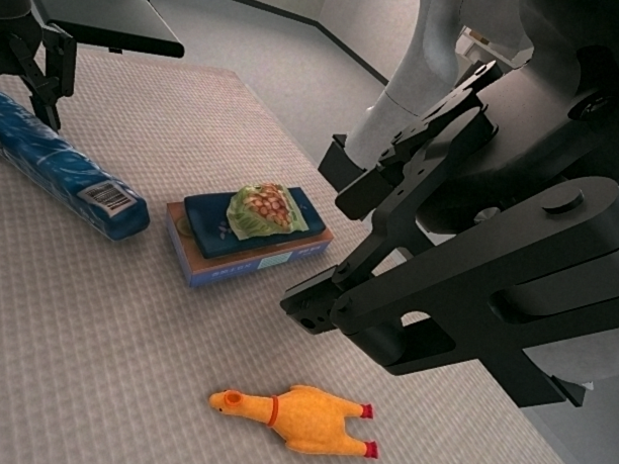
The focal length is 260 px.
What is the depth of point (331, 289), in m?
0.097
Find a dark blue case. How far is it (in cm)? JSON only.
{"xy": [201, 215], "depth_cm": 28.7}
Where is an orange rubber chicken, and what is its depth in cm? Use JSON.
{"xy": [303, 412], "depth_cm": 22.4}
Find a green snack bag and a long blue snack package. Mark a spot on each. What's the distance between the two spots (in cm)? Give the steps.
Green snack bag: at (261, 202), depth ≈ 30.3 cm
Long blue snack package: at (66, 174), depth ≈ 26.0 cm
Offset in the image plane ≈ 18.8 cm
Depth offset = 30.3 - 26.0 = 4.3 cm
Distance = √(offset in the image plane² + depth offset²) = √(18.8² + 4.3²) = 19.3 cm
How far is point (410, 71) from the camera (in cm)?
48.3
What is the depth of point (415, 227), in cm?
8.2
